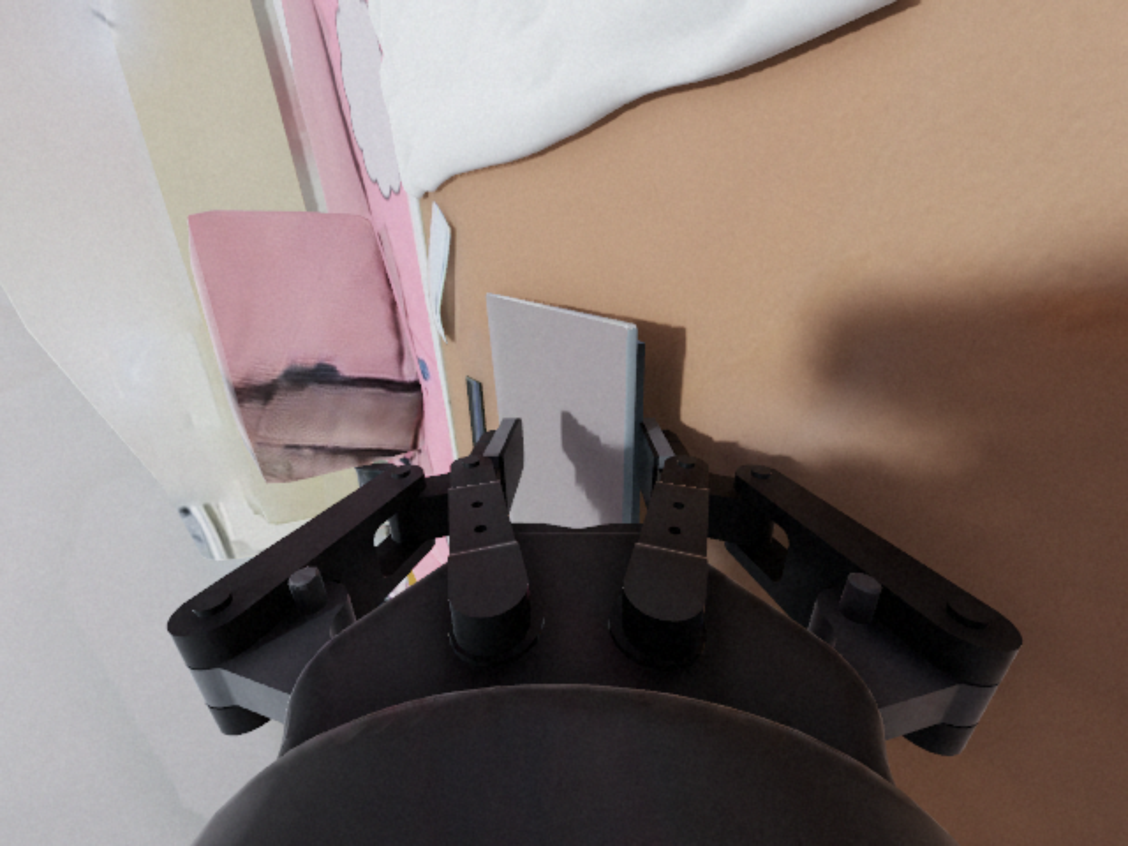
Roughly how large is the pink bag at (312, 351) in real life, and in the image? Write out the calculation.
Actual span: about 33.2 cm
Opposite edges: (274, 211), (345, 468)
Apparent span = sqrt((345 - 274)^2 + (468 - 211)^2) = 267 px
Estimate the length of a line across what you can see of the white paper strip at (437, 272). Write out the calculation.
Actual span: about 10.9 cm
Opposite edges: (436, 327), (440, 211)
Apparent span = sqrt((440 - 436)^2 + (327 - 211)^2) = 116 px
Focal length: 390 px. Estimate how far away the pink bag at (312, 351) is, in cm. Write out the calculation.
Depth = focal length * actual span / apparent span = 390 * 33.2 / 267 = 48.5 cm
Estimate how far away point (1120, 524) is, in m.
0.069
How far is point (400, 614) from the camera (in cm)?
6.5
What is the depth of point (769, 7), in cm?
8.4
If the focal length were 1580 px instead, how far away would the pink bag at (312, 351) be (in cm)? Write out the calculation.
Depth = focal length * actual span / apparent span = 1580 * 33.2 / 267 = 196.5 cm
